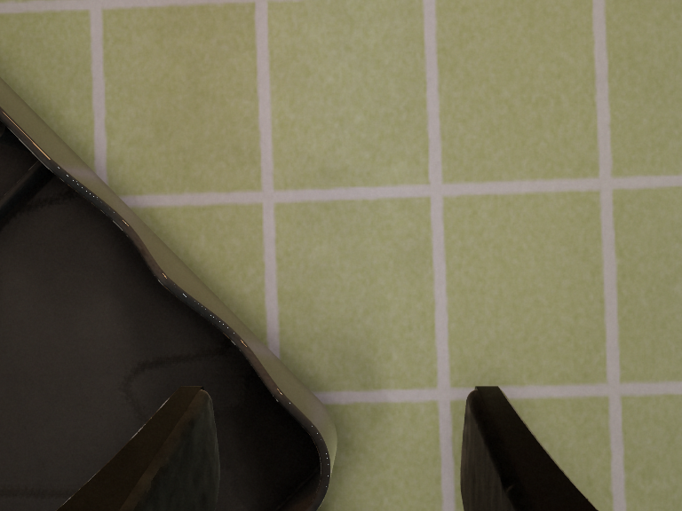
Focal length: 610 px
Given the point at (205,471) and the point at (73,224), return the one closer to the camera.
the point at (205,471)

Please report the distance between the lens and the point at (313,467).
approx. 0.141 m

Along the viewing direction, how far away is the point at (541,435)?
approx. 0.140 m

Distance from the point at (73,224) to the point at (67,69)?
approx. 0.038 m

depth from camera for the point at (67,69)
approx. 0.150 m

